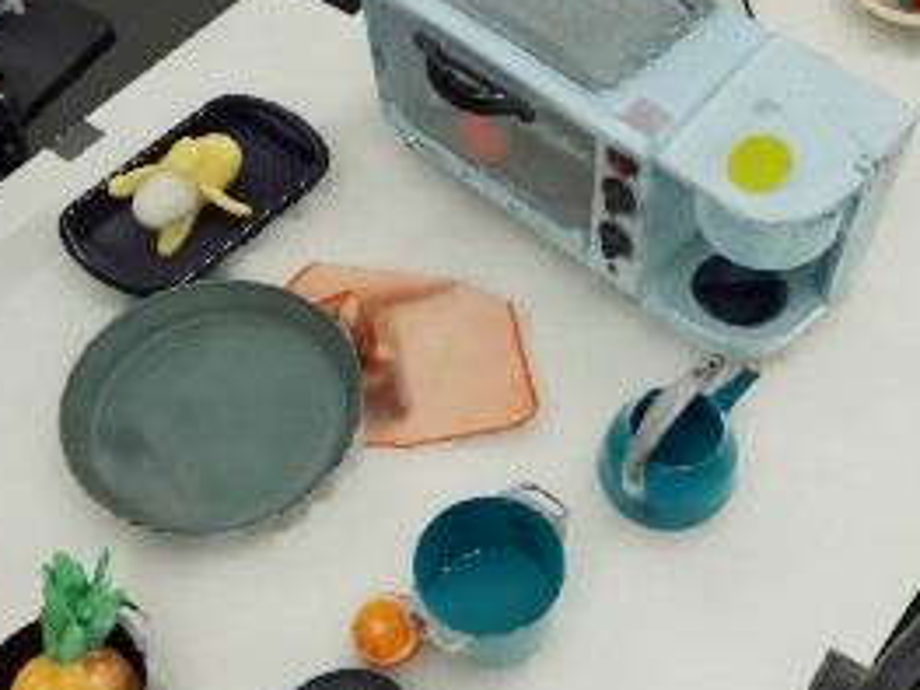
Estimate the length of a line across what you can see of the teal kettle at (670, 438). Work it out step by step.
True span ≈ 10.9 cm
Edge pixels: (605, 425), (737, 453)
Span in the image = √((737 - 605)² + (453 - 425)²) = 135 px
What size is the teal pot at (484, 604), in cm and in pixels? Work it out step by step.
True span ≈ 13.0 cm
Edge pixels: (472, 664), (500, 494)
Span in the image = √((500 - 472)² + (664 - 494)²) = 172 px
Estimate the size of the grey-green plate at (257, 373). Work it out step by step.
True span ≈ 25.1 cm
Edge pixels: (59, 408), (363, 408)
Span in the image = 363 - 59 = 304 px
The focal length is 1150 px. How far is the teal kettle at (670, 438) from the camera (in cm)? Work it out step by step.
Distance from the camera = focal length · true span / span in the image = 1150 · 10.9 / 135 = 92.9 cm
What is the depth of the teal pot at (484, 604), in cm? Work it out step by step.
Distance from the camera = focal length · true span / span in the image = 1150 · 13.0 / 172 = 86.9 cm
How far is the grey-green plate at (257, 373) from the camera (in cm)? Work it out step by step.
Distance from the camera = focal length · true span / span in the image = 1150 · 25.1 / 304 = 95.0 cm
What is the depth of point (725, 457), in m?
0.918
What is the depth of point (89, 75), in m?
2.278
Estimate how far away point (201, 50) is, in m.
1.208
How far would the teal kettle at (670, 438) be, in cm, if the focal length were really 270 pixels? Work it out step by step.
Distance from the camera = focal length · true span / span in the image = 270 · 10.9 / 135 = 21.8 cm
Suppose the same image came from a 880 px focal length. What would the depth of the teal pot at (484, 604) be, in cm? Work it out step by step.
Distance from the camera = focal length · true span / span in the image = 880 · 13.0 / 172 = 66.5 cm
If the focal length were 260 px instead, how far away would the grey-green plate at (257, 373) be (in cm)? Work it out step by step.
Distance from the camera = focal length · true span / span in the image = 260 · 25.1 / 304 = 21.5 cm
